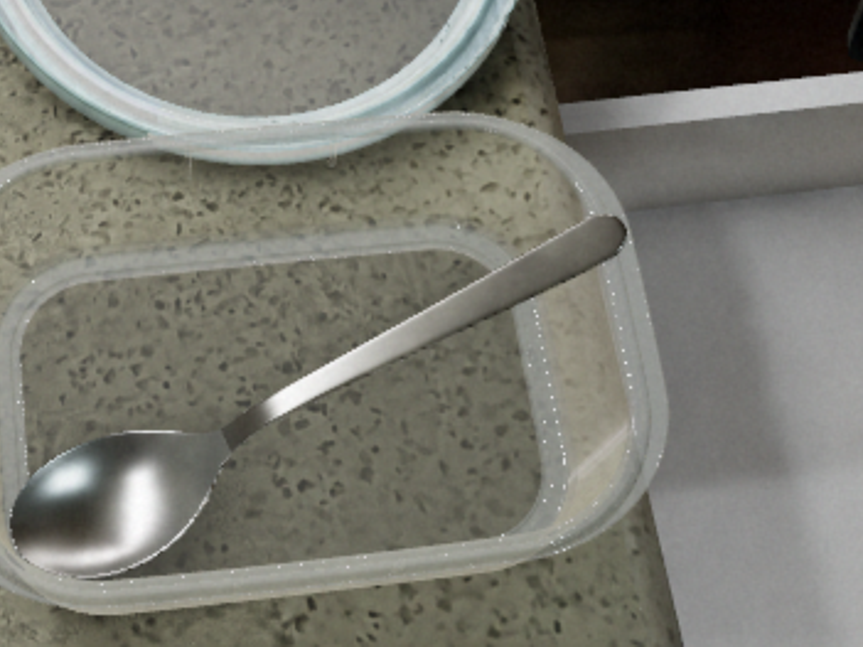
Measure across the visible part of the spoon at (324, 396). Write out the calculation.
Actual size ≈ 18.7 cm
Endpoints: (17, 550), (621, 248)
Size in the image = √((621 − 17)² + (550 − 248)²) = 675 px
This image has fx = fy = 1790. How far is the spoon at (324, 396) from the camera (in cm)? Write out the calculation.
Depth = focal length × actual size ÷ size in the image = 1790 × 18.7 ÷ 675 = 49.6 cm
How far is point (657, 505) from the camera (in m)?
0.656
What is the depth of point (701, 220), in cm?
70.5
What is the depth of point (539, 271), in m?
0.490
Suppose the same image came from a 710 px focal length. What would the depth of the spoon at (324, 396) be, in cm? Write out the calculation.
Depth = focal length × actual size ÷ size in the image = 710 × 18.7 ÷ 675 = 19.7 cm
